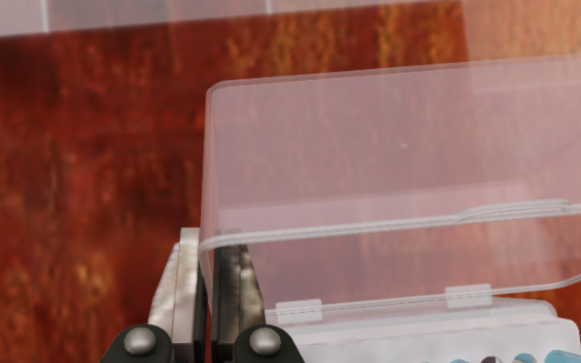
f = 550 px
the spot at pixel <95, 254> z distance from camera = 0.221 metres
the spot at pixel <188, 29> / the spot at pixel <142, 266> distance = 0.103 metres
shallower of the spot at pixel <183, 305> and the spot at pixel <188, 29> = the spot at pixel <183, 305>
